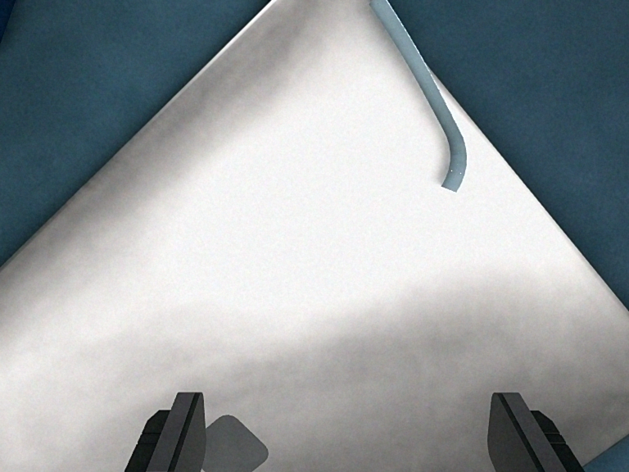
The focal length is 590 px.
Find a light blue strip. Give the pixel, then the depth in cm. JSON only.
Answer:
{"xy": [412, 61], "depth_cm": 19.2}

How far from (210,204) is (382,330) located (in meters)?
0.079

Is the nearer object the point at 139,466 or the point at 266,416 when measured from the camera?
the point at 139,466

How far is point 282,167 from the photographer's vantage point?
0.206 meters

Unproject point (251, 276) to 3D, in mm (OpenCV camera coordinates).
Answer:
(-23, 15, 216)

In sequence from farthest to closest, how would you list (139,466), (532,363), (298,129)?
(532,363), (298,129), (139,466)

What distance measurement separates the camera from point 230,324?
0.725 ft

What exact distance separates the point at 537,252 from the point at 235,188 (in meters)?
0.111

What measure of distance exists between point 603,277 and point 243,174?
5.69 inches

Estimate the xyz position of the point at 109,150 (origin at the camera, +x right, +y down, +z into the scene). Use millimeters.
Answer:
(-75, -31, 216)

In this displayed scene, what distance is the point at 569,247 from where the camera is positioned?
0.215m

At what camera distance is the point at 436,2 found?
20.3 cm

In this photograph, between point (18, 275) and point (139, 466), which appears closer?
point (139, 466)

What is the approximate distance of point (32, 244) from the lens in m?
0.216

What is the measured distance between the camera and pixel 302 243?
0.213 m

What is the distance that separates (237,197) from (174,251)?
0.031m

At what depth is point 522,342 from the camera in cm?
22.2

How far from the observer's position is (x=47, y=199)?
0.726 feet
